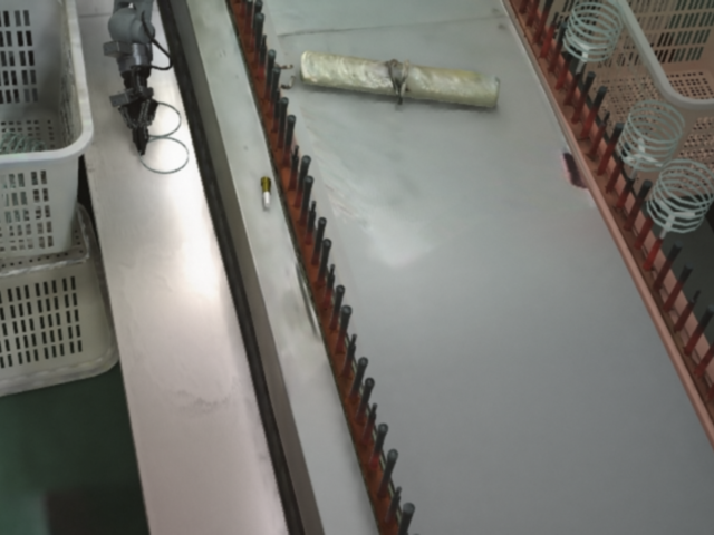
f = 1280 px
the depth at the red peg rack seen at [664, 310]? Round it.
Around 8 feet.
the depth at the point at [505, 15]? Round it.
Around 10 feet.
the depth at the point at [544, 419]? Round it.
Around 8 feet.
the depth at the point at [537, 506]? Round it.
Around 7 feet.
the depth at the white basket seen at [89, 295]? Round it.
Around 10 feet.
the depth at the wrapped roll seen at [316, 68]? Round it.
Around 9 feet.
